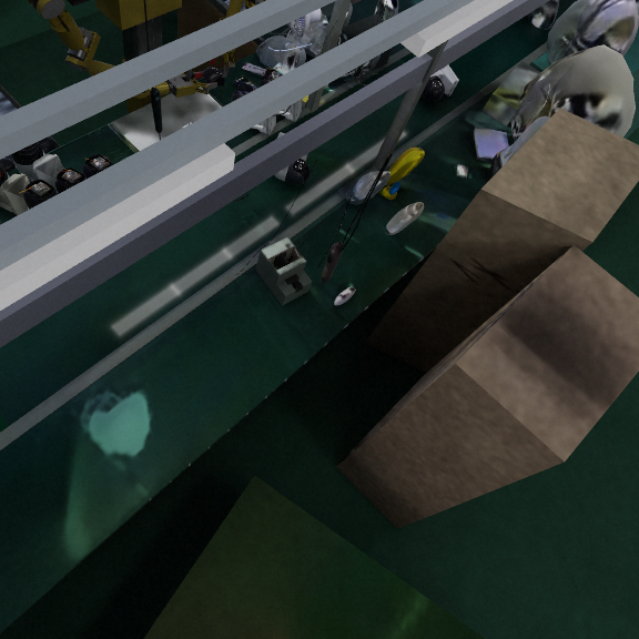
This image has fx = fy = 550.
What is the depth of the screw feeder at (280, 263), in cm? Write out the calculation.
Physical span ~ 23.1 cm
Endpoints: (267, 246), (302, 294)
Span in the image = sqrt((302 - 267)**2 + (294 - 246)**2) = 59 px
Depth = focal length * physical span / span in the image = 550 * 23.1 / 59 = 215.3 cm
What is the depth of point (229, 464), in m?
2.522
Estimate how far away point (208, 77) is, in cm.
231.4
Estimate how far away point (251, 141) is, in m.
2.420
